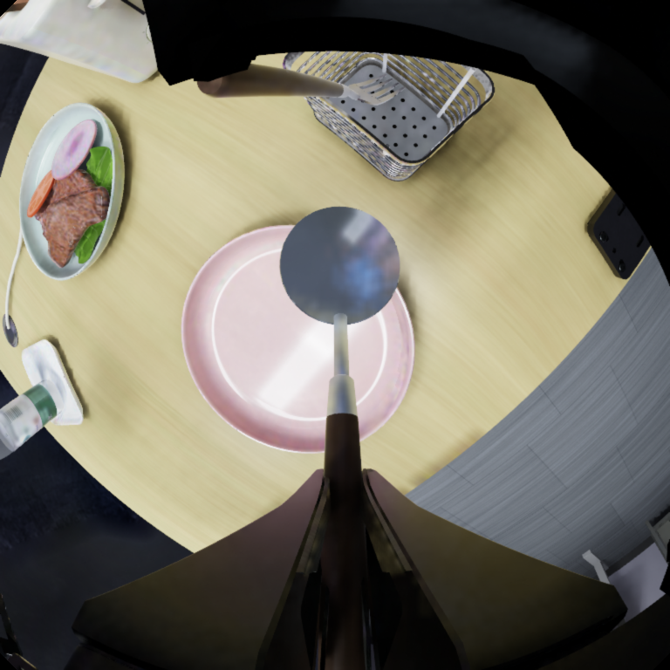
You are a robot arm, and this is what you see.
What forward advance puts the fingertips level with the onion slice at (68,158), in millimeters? approx. 185mm
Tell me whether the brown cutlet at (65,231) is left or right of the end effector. left
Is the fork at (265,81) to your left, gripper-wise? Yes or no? yes
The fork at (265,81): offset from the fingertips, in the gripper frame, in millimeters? left: 26mm, then up: 132mm, then forward: 16mm
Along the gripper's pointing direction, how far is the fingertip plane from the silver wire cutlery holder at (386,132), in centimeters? approx. 15.9cm
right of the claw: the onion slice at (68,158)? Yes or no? no
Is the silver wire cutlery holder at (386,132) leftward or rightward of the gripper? right
